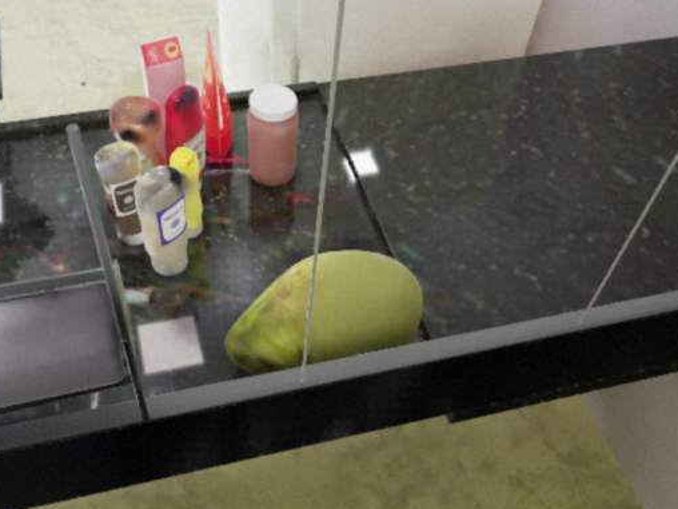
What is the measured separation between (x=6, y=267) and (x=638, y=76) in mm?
1087

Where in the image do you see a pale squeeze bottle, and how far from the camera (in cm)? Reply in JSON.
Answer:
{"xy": [164, 230], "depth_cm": 92.6}

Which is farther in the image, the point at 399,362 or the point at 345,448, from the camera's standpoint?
the point at 345,448

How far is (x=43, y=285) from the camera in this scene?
651 millimetres

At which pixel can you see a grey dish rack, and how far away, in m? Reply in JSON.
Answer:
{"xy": [119, 310], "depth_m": 0.585}

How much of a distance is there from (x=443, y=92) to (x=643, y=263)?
437mm

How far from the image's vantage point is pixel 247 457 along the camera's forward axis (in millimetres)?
833

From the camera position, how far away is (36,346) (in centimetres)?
63.4

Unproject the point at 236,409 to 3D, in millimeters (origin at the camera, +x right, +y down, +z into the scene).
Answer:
(-103, 156, 745)

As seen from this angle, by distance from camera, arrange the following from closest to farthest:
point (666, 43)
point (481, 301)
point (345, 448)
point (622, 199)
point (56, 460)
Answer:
1. point (56, 460)
2. point (481, 301)
3. point (622, 199)
4. point (666, 43)
5. point (345, 448)

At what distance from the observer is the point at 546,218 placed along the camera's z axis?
1.105 m

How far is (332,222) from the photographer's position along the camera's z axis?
1.085 meters

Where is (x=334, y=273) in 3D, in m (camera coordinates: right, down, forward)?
(-0.006, 0.021, 0.831)

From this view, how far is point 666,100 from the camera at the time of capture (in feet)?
4.309

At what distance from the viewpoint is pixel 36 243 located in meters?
1.014

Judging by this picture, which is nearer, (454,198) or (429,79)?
(454,198)

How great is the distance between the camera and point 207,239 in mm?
1044

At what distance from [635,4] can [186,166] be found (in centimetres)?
113.3

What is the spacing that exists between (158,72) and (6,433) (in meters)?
0.547
